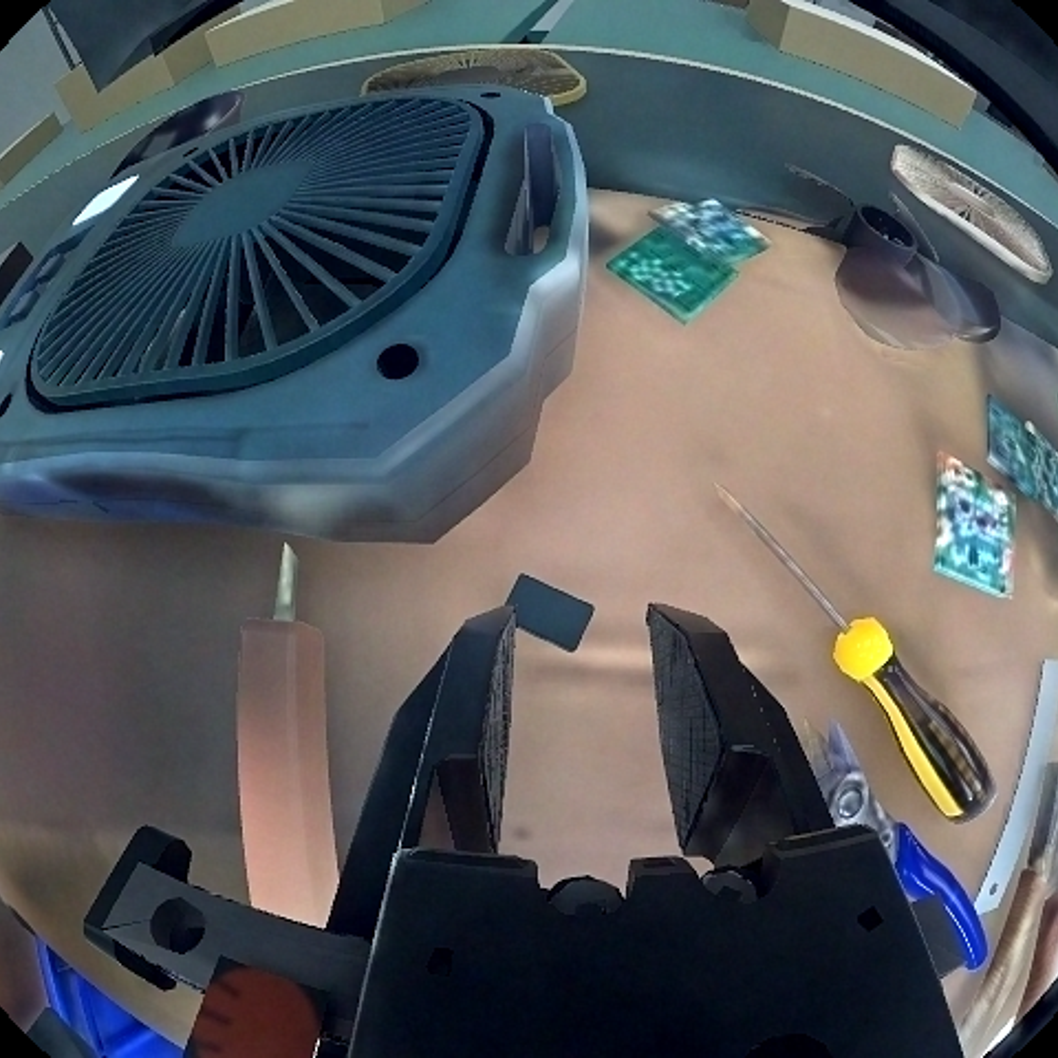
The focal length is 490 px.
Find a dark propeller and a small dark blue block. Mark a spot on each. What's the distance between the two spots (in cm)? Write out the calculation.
Dark propeller: pixel (900, 278), depth ≈ 15.3 cm
Small dark blue block: pixel (560, 613), depth ≈ 11.4 cm
Difference in the image plane ≈ 20.2 cm
Depth difference = 15.3 - 11.4 = 3.9 cm
Distance = √(difference in the image plane² + depth difference²) = √(20.2² + 3.9²) = 20.6 cm
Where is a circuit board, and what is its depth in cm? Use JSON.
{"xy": [990, 525], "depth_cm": 12.4}
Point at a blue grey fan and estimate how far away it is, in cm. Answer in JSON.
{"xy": [225, 369], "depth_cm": 8.8}
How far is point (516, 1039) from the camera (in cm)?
1.5
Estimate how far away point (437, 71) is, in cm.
25.0
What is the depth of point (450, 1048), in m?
0.014
